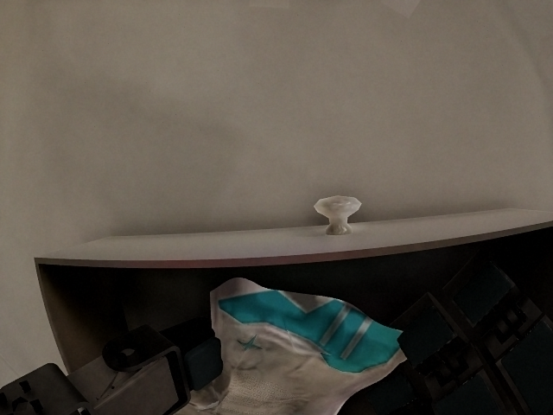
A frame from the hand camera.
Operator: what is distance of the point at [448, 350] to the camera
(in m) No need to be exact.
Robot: 0.09 metres
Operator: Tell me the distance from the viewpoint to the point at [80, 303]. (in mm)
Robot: 92 millimetres
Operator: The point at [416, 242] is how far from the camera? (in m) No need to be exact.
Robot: 0.07 metres
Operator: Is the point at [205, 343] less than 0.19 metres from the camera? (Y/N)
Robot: Y
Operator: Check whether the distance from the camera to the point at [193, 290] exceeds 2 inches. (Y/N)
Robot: Y
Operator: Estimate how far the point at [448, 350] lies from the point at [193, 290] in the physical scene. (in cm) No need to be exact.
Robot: 12 centimetres
